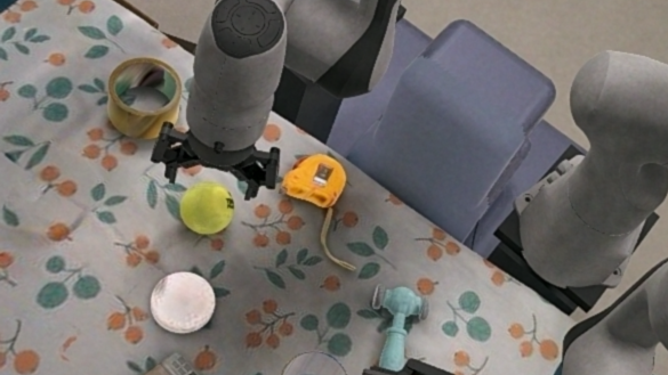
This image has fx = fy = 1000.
* **grip width for the yellow tennis ball at x=216, y=201:** 0.2 feet.
* **gripper opening for the yellow packing tape roll at x=143, y=65:** 0.3 feet.
* **camera depth of the yellow tape measure at x=315, y=182:** 4.4 feet.
